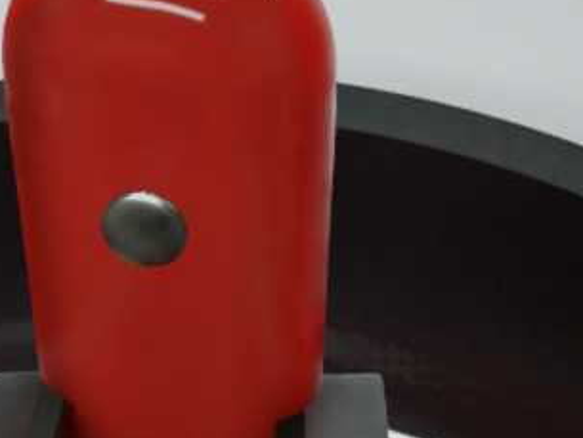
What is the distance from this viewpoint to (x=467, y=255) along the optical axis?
21.8cm

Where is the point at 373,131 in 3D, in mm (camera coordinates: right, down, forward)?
(12, -13, 208)

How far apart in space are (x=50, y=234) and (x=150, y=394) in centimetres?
1.2

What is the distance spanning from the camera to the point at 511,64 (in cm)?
27.9

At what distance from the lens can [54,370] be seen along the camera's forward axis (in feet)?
0.287

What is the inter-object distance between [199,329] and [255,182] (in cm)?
1.0

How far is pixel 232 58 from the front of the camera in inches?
2.88

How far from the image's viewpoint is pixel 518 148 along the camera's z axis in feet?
0.671

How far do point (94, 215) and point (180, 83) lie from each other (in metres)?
0.010

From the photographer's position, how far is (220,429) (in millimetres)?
86

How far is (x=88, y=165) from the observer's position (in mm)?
78

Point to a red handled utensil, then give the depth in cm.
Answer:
(167, 272), 8.0 cm

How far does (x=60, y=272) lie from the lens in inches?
3.25

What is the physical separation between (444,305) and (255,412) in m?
0.145

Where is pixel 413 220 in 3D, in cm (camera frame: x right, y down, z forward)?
(1.9, 0.0, 21.8)
